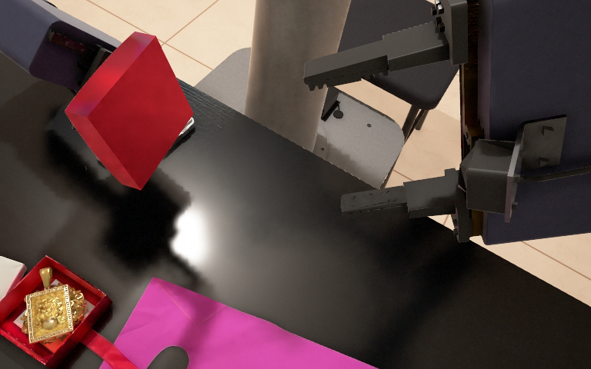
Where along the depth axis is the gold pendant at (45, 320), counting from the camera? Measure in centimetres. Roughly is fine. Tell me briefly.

43 cm from the camera.

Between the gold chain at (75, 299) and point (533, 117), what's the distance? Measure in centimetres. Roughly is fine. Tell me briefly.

Roughly 43 cm in a straight line.

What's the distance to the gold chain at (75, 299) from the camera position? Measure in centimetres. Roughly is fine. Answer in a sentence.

It's 45 cm away.

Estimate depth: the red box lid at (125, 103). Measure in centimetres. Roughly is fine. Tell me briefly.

About 30 cm from the camera.

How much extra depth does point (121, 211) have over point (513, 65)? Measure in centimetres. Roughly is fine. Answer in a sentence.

It's 34 cm farther away.

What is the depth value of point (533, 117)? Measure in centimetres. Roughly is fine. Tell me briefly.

Somewhere near 20 cm.

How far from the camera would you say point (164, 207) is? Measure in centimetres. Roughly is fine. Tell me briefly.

53 cm.

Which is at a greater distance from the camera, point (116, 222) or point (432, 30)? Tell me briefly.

Looks like point (116, 222).

